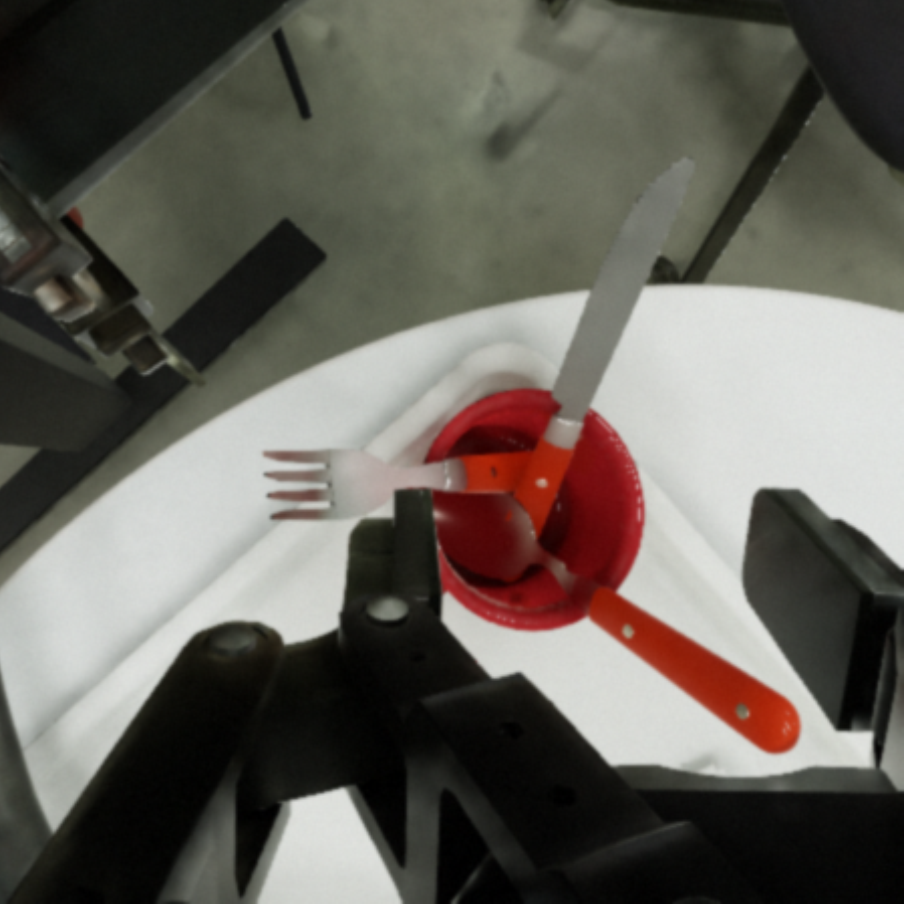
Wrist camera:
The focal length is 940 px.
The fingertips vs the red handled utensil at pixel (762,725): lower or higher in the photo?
higher
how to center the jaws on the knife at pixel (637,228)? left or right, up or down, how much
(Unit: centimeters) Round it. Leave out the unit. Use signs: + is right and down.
+5, -3
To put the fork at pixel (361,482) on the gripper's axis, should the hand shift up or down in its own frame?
down
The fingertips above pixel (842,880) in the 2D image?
yes
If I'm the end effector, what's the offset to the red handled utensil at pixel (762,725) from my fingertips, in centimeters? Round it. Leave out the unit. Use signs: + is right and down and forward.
+8, +11, +8
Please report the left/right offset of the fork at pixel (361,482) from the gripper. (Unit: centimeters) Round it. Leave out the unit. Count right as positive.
-4
